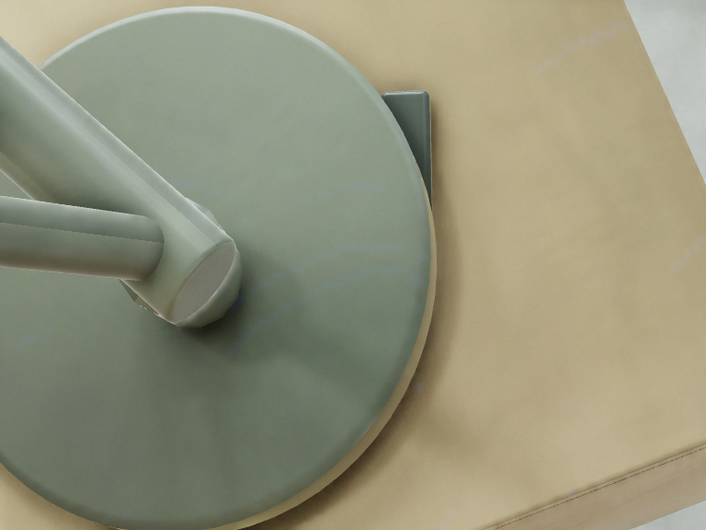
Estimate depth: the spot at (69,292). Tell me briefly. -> Maybe 69.2 centimeters.
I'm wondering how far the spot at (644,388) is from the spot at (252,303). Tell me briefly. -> About 15.5 centimeters, straight-line.
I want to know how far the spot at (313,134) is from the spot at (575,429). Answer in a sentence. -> My estimate is 15.2 centimeters.
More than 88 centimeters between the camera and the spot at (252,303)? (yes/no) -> No.
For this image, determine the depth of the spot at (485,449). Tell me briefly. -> 69.5 centimeters or so.
